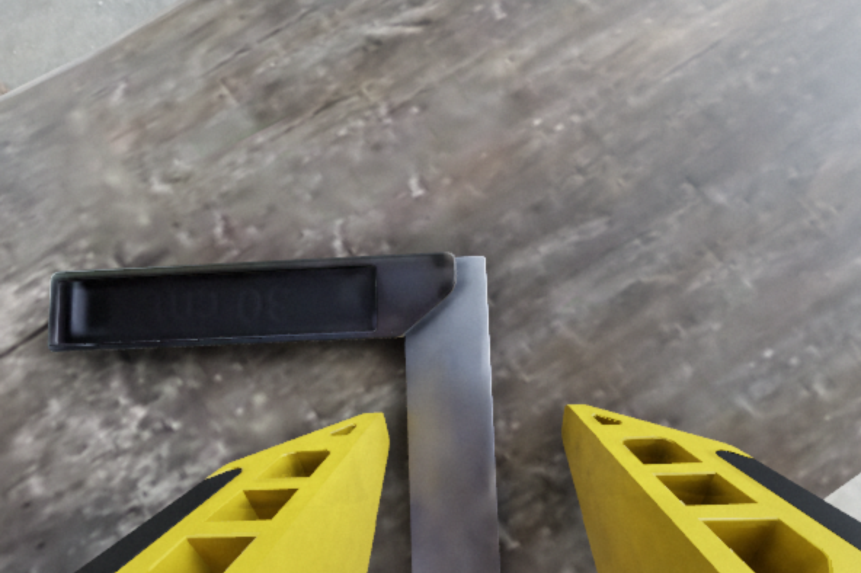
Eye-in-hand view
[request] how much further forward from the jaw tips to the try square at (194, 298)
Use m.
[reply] 0.020 metres
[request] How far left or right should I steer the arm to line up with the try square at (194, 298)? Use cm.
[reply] 8.7 centimetres left
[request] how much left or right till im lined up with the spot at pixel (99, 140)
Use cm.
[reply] 13.7 centimetres left
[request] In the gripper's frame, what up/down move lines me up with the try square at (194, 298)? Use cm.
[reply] 3.2 centimetres up
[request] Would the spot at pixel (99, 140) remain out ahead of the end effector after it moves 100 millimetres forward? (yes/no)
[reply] no
